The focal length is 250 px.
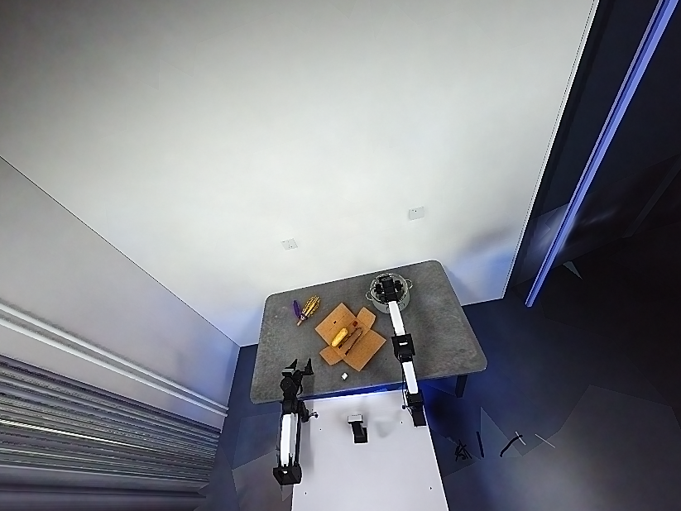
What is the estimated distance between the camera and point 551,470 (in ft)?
5.370

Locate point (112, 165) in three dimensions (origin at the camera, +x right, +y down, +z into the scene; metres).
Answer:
(-1.133, -0.456, 1.197)

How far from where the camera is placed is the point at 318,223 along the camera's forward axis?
1568 millimetres

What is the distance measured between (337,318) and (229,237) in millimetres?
880

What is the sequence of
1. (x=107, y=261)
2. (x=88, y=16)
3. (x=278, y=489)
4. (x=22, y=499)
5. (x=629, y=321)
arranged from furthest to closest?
(x=629, y=321), (x=278, y=489), (x=107, y=261), (x=22, y=499), (x=88, y=16)

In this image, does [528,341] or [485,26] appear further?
[528,341]

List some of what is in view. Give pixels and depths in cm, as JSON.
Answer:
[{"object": "box", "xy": [331, 331], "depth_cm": 170.0}]

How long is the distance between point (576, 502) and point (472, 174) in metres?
1.893

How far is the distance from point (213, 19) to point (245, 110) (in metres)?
0.306

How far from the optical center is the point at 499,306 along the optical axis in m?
2.320

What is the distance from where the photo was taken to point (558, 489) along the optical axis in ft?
5.194

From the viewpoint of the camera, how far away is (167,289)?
6.334ft

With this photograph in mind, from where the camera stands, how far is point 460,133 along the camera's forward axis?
1.219 m

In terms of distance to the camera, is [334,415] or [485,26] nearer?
[485,26]

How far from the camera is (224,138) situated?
3.756 feet

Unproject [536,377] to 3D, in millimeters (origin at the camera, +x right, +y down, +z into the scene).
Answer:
(1403, 856, 1935)

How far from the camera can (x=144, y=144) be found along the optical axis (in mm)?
1134

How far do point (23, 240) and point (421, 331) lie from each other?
211.3 centimetres
